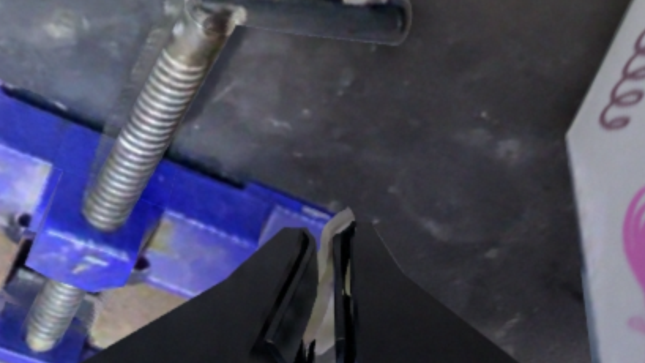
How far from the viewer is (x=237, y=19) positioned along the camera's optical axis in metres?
0.29

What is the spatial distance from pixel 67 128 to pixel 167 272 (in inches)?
2.19

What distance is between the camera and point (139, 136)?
306mm

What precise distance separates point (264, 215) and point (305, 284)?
0.715 ft

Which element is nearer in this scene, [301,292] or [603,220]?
[301,292]

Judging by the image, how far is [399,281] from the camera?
0.485ft

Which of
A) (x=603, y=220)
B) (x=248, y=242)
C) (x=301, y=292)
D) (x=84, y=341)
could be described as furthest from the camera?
(x=84, y=341)

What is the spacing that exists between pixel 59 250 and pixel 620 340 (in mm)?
163

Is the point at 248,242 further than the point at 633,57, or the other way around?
the point at 248,242

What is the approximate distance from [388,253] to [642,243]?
117 millimetres

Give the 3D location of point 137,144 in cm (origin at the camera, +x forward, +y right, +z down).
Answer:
(30.8, -5.1, -1.0)

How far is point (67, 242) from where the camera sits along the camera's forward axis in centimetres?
32.2

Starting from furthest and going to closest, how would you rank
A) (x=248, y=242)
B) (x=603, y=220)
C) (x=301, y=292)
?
(x=248, y=242) → (x=603, y=220) → (x=301, y=292)

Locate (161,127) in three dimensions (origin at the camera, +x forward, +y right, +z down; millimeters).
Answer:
(303, -44, -15)

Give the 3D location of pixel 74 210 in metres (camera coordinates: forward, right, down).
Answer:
(0.329, -0.073, 0.009)

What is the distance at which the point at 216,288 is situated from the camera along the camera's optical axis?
148mm

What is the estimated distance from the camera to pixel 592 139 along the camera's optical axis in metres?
0.32

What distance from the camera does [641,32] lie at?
0.966ft

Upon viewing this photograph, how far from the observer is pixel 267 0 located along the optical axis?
0.29 m

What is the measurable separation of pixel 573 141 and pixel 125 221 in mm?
138

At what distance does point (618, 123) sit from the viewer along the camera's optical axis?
11.61 inches
